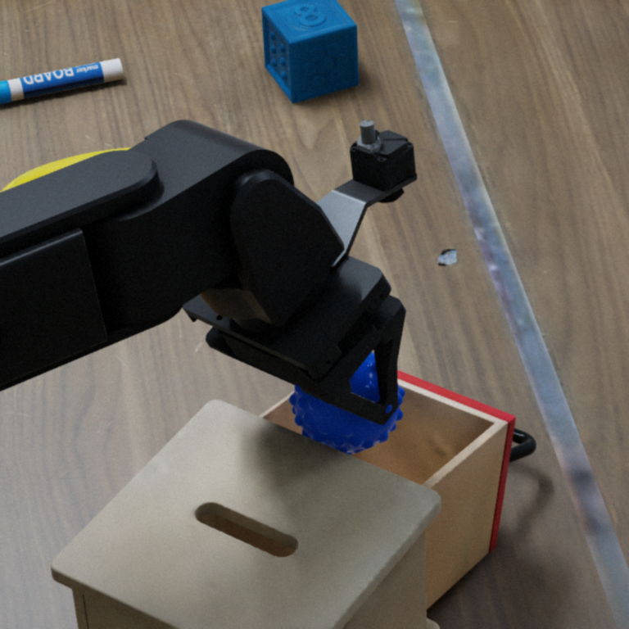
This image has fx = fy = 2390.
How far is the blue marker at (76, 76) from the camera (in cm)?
176.7
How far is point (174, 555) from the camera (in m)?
1.232
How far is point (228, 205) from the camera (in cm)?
115.0
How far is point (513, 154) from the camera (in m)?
1.690
